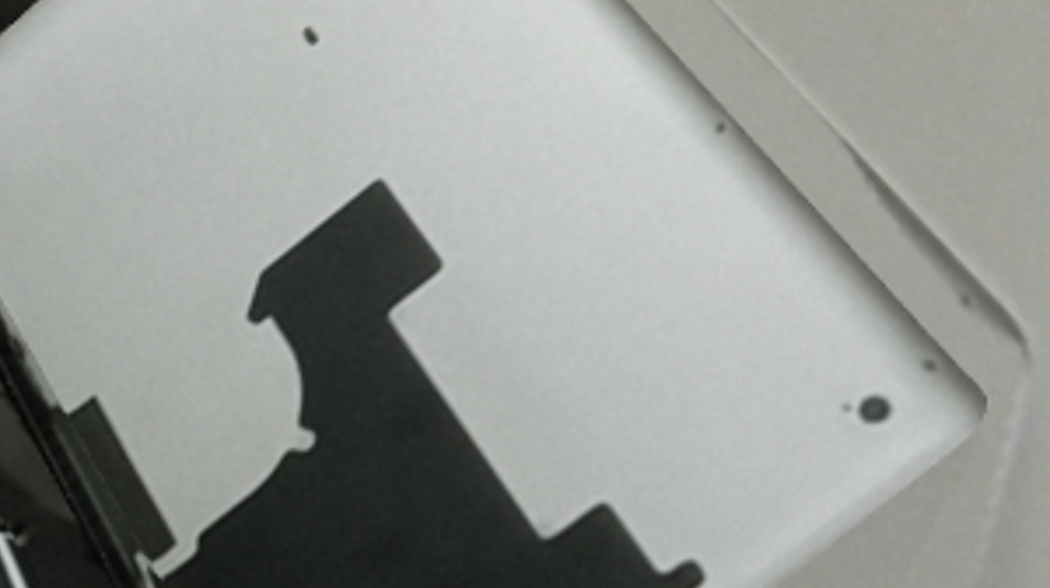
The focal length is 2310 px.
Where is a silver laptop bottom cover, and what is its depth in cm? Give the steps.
Position in the image: (369, 365)
Endpoints: (105, 571), (682, 60)
Size in the image = √((682 - 105)² + (571 - 60)²) = 771 px
Physical size ≈ 22.4 cm
Distance from the camera = focal length × physical size / size in the image = 2310 × 22.4 / 771 = 67.1 cm
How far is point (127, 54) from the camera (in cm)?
76.7
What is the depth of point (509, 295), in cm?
65.8
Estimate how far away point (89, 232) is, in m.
0.745
